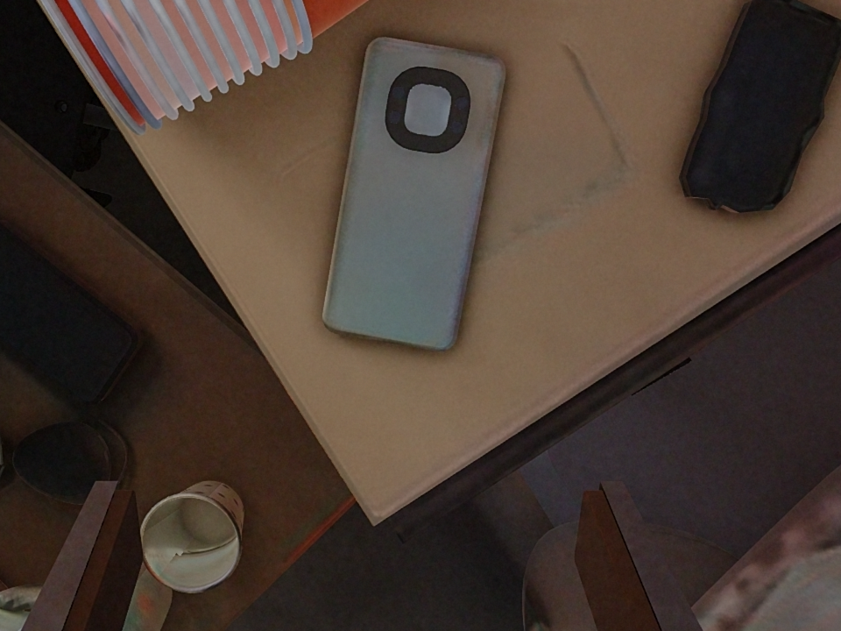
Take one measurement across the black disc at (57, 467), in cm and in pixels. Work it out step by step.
True size ≈ 6.7 cm
Opposite edges: (34, 489), (96, 431)
Size in the image = √((96 - 34)² + (489 - 431)²) = 85 px
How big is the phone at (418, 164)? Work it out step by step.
True size ≈ 16.1 cm
Opposite edges: (389, 342), (438, 45)
Size in the image = √((438 - 389)² + (342 - 45)²) = 301 px
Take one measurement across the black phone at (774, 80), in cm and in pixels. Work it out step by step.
True size ≈ 11.1 cm
Opposite edges: (718, 209), (808, 5)
Size in the image = √((808 - 718)² + (209 - 5)²) = 223 px
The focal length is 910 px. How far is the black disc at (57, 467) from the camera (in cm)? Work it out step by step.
Depth = focal length · true size / size in the image = 910 · 6.7 / 85 = 71.7 cm
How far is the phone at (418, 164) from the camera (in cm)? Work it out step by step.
Depth = focal length · true size / size in the image = 910 · 16.1 / 301 = 48.7 cm
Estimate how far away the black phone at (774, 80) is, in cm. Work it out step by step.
Depth = focal length · true size / size in the image = 910 · 11.1 / 223 = 45.3 cm
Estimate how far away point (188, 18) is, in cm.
35.5
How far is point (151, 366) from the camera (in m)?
0.72
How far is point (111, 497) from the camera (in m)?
0.15
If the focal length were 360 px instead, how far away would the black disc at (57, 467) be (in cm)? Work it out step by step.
Depth = focal length · true size / size in the image = 360 · 6.7 / 85 = 28.4 cm
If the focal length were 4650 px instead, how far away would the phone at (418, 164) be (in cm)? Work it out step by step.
Depth = focal length · true size / size in the image = 4650 · 16.1 / 301 = 248.7 cm
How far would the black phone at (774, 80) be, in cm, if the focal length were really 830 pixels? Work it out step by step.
Depth = focal length · true size / size in the image = 830 · 11.1 / 223 = 41.3 cm
